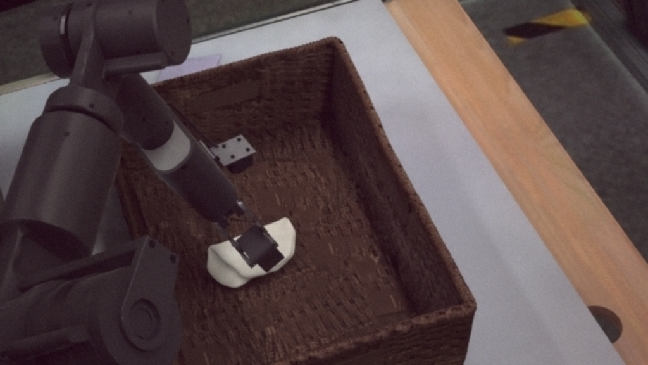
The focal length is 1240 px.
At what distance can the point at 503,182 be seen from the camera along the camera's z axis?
4.391 feet

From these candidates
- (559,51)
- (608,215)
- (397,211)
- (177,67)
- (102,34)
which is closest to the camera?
(102,34)

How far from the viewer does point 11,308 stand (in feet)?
2.374

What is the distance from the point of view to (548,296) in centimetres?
123.1

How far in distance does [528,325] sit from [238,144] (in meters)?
0.334

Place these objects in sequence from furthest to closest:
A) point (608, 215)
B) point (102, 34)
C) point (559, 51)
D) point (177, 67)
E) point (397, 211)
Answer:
point (559, 51) > point (177, 67) > point (608, 215) > point (397, 211) > point (102, 34)

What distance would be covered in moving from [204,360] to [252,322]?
6.3cm

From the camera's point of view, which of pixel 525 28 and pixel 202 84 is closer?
pixel 202 84

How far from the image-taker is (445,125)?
1401 millimetres

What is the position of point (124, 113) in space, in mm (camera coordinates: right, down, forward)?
(-161, -55, 1004)

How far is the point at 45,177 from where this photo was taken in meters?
0.828

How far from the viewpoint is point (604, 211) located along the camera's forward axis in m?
1.334

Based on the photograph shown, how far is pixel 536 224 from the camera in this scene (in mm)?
1325

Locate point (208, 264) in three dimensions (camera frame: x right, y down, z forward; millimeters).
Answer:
(-117, 83, 1257)

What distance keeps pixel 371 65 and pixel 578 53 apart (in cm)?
102.8

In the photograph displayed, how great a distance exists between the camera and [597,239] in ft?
4.294

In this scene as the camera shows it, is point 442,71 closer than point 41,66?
Yes

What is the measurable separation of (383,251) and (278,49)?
34.6 centimetres

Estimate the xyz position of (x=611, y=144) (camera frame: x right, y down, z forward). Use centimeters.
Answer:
(51.6, -6.8, 223.0)

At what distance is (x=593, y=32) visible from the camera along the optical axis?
2.441 meters

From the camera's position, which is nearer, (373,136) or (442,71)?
(373,136)

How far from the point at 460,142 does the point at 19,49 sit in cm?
132.8

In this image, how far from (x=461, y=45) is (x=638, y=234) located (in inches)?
27.94
